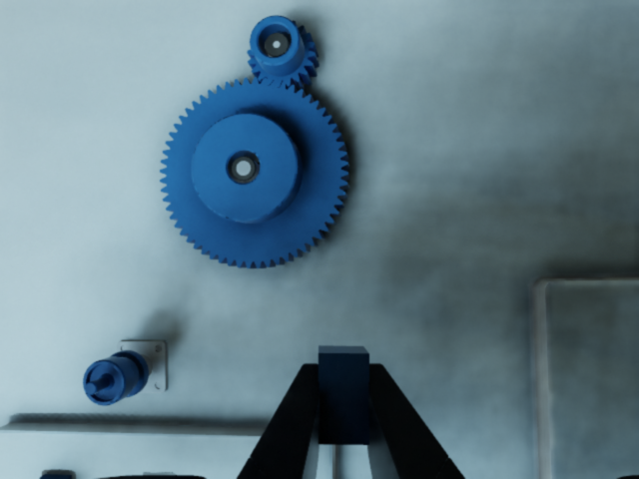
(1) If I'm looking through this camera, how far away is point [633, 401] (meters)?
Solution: 0.154m
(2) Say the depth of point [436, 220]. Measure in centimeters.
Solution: 17.6cm
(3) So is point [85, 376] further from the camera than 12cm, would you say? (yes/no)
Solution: yes
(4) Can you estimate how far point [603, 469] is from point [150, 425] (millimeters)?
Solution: 142mm
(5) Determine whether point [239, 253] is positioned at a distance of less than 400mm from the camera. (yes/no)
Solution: yes
